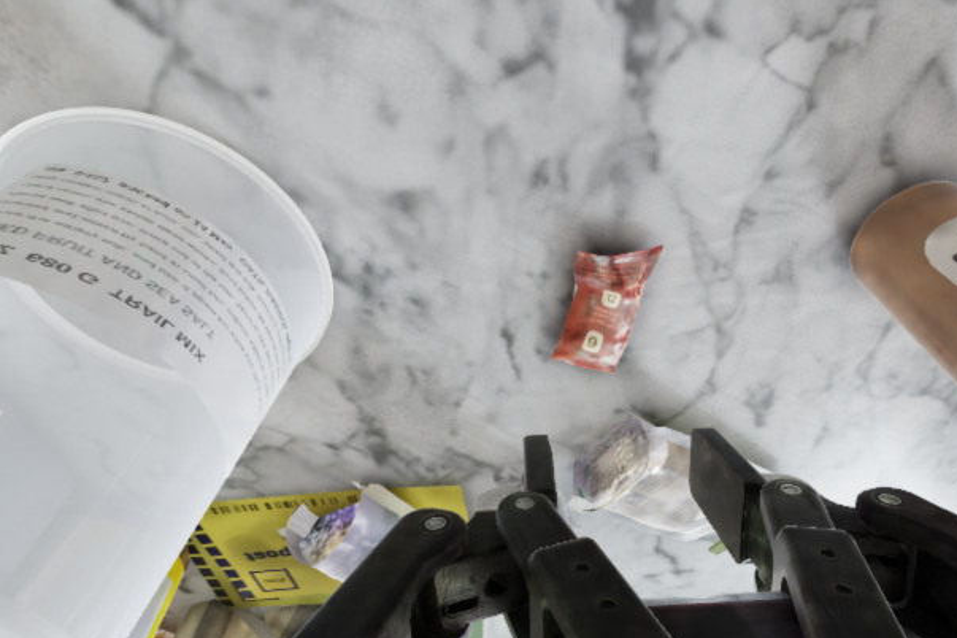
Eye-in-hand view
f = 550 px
Identify whether the yellow envelope is left or right of the gripper in the image. -> left
What is the depth value of the red packet seen at x=603, y=297? [centimetres] -> 21.4
Distance from the end of the fingers to the spot at pixel x=576, y=456, please. [centimetres] -> 12.7
left or right of the jaws: the spot at pixel x=129, y=10 -> left
To center the spot at pixel x=551, y=264 on the gripper's axis, what sideways and vertical motion is required? [centimetres] -> 1.5 to the left, then 5.3 up
If the hand keeps moving straight where it points, how far until the fingertips are level with the spot at pixel x=129, y=10? [centimetres] -> 2.8
camera to the yellow envelope distance pls
[centimetres] -> 33.5
